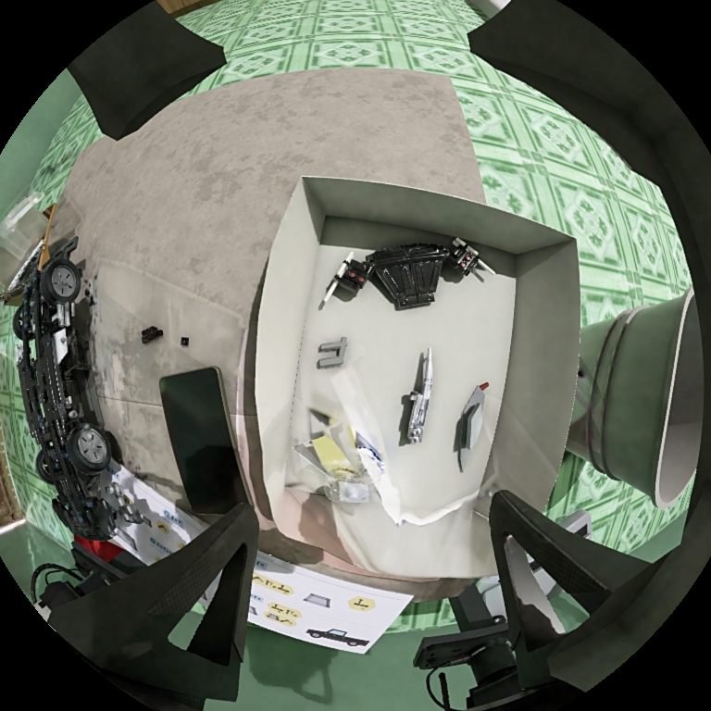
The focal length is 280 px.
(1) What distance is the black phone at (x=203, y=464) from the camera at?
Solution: approximately 235 millimeters
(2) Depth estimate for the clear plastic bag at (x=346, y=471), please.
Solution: approximately 221 millimeters
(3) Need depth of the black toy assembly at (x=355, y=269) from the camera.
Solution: approximately 223 millimeters
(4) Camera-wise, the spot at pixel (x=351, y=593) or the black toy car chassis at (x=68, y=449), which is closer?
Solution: the black toy car chassis at (x=68, y=449)
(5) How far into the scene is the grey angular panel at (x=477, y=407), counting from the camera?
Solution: approximately 226 millimeters
